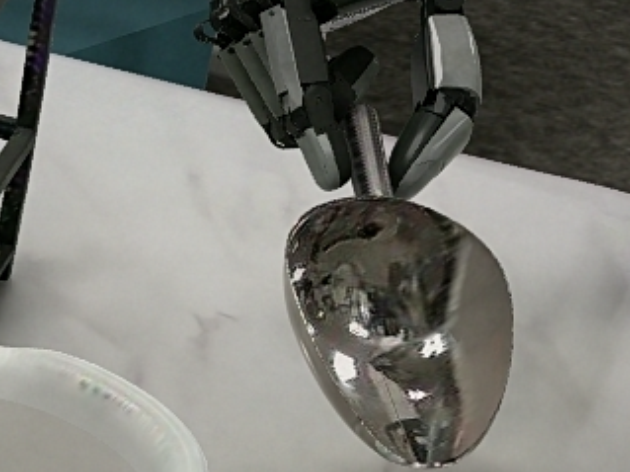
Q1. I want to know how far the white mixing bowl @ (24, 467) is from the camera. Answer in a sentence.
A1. It's about 4.9 ft away.

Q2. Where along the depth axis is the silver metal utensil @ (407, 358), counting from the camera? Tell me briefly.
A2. Depth: 5.5 ft.

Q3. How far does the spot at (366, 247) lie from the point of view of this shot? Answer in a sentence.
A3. It's roughly 5.6 ft from the lens.

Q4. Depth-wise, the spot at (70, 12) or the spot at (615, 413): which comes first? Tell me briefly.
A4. the spot at (615, 413)

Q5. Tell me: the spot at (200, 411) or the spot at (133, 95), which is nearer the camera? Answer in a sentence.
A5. Pretty sure it's the spot at (200, 411).

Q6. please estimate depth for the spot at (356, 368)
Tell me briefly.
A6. Roughly 5.4 ft.

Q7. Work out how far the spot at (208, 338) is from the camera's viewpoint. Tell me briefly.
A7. Approximately 6.1 ft.

